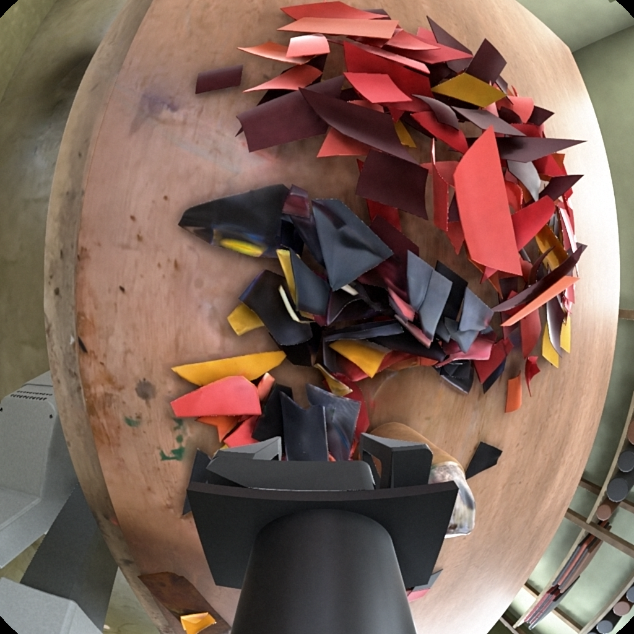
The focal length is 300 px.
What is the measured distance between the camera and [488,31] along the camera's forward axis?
0.900 feet

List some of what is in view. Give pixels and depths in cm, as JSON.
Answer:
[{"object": "tapered salmon scrap", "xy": [234, 402], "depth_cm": 21.7}, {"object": "dark slate-blue scrap", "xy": [346, 251], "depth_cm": 20.9}, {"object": "long yellow scrap", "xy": [254, 367], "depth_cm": 22.4}, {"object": "long black scrap", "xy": [306, 434], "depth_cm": 22.4}]

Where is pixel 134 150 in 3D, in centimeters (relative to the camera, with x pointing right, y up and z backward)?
(-14.6, 13.2, -18.3)

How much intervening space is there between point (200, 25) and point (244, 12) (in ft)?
0.16

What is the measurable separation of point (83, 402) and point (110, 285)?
113mm

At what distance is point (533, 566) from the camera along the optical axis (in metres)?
0.49

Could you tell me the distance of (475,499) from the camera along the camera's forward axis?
327 mm

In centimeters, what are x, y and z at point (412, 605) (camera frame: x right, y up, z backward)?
(16.8, -51.0, -33.6)

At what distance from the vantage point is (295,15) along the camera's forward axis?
192 mm

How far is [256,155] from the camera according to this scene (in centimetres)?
21.1

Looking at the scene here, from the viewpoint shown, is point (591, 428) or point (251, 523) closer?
point (251, 523)

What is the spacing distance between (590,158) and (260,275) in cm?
68.7

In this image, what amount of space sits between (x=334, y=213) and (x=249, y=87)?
14.3 centimetres

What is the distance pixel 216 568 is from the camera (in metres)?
0.10

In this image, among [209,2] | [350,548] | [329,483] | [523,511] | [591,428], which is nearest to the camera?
[350,548]

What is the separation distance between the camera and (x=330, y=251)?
208 millimetres

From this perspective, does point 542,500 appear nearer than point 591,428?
Yes

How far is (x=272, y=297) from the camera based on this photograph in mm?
218
